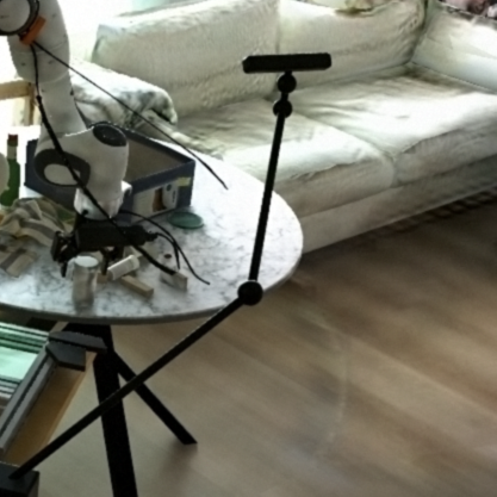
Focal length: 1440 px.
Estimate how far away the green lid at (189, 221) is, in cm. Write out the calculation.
True size ≈ 8.5 cm
Edges: (168, 221), (203, 221)
Size in pixels = 203 - 168 = 35 px
Distance from the camera = focal length * true size / size in pixels = 1440 * 8.5 / 35 = 349.7 cm
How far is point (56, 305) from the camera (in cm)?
293.2
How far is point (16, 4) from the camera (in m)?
2.430
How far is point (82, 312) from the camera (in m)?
2.916
